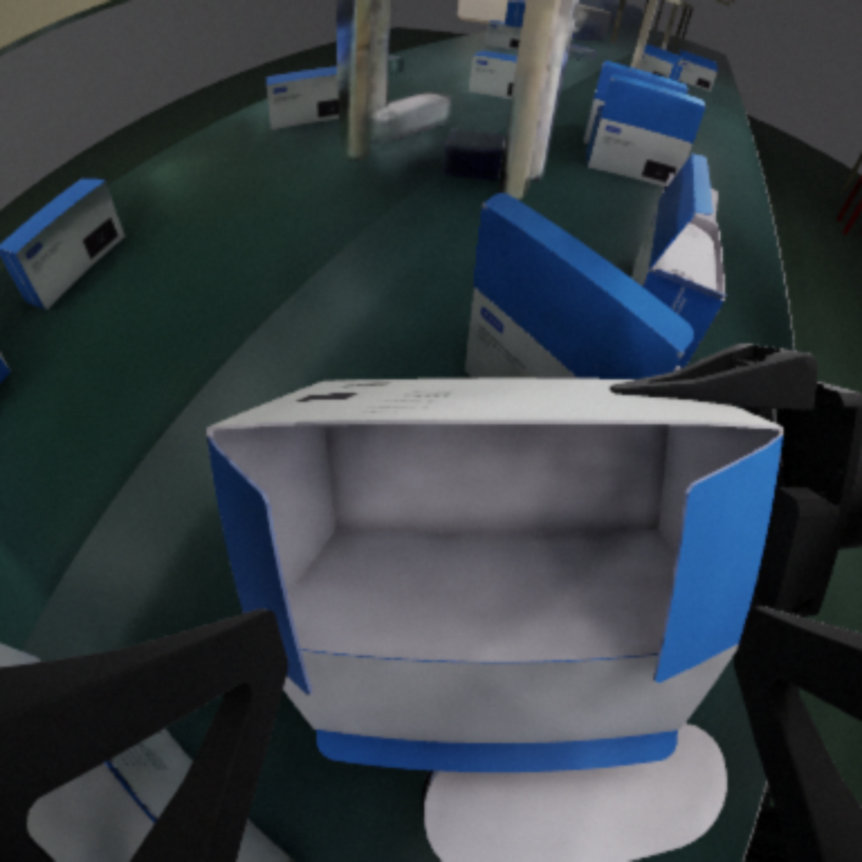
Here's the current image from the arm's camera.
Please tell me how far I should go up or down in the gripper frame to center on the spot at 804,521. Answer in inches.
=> Down: 0.7 in
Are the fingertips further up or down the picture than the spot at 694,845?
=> Up
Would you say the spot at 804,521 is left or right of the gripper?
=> Right
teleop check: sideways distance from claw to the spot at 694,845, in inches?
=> Right: 5.6 in
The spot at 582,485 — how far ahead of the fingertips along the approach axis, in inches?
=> 6.4 in
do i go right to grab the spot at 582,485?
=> Yes
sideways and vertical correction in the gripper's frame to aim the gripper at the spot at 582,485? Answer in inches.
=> Right: 1.5 in, down: 1.2 in
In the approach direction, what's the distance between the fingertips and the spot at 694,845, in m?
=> 0.096 m
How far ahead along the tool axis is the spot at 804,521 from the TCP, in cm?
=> 8.1 cm
